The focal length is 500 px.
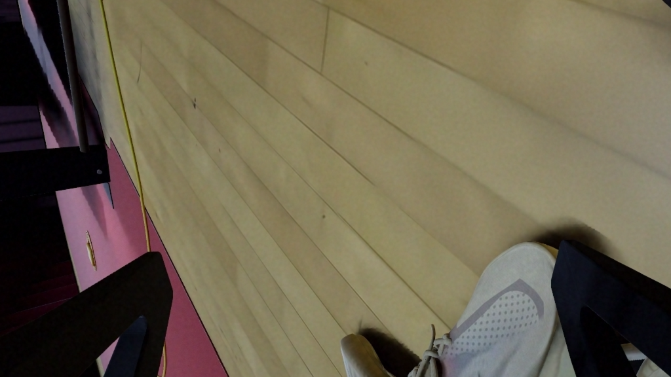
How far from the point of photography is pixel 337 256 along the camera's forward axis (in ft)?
1.706

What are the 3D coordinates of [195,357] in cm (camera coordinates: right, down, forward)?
(-33.2, 40.0, 118.6)

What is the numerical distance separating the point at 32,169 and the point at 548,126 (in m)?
1.815

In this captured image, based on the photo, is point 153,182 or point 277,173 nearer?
point 277,173

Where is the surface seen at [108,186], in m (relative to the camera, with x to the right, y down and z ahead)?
(-0.868, -0.009, 1.914)

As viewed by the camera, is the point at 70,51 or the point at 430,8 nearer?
the point at 430,8

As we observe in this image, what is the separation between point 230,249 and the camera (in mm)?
814

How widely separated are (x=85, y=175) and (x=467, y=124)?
5.795ft

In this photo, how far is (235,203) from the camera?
75.4cm

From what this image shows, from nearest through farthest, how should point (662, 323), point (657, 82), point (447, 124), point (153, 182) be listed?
point (662, 323) < point (657, 82) < point (447, 124) < point (153, 182)

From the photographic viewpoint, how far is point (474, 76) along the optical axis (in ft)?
1.058

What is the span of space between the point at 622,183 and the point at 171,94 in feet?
2.765

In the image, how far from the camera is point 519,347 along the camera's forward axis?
0.864ft

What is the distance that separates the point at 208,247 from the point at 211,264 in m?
0.032

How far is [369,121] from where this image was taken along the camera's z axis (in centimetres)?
42.7

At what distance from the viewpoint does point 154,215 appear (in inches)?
50.97

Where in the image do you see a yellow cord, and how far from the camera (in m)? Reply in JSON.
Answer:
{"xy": [134, 160], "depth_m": 1.359}

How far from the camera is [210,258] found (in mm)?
926
